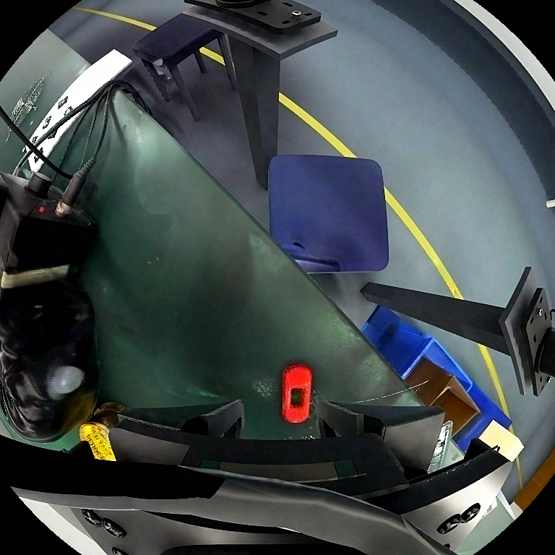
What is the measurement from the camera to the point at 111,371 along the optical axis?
18.6cm

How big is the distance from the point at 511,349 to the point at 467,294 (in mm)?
1008

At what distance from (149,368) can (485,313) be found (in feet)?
1.686

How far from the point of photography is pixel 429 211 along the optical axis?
921 mm

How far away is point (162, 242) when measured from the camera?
18.1 centimetres

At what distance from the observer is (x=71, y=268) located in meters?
0.160

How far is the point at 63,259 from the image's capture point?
14.6 centimetres

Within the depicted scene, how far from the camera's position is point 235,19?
16.5 cm

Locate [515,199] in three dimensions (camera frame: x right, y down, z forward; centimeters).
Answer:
(161.1, -53.0, 92.6)

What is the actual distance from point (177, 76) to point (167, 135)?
757 mm

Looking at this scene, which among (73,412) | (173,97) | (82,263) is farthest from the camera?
(173,97)

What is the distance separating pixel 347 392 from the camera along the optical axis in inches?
7.52

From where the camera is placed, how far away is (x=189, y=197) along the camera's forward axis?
0.588 feet

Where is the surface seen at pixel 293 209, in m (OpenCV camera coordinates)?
(0.034, -0.150, 0.500)

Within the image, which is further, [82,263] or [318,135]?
[318,135]

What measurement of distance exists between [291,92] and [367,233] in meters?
0.880

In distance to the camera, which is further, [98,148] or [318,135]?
[318,135]
